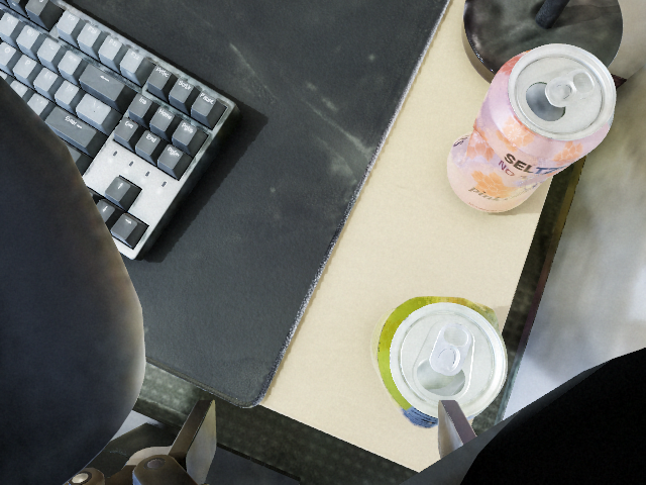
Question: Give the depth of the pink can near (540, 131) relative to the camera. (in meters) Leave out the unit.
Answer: 0.232

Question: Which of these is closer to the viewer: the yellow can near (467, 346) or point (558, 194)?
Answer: yellow can near (467, 346)

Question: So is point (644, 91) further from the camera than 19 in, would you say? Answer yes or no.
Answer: Yes.

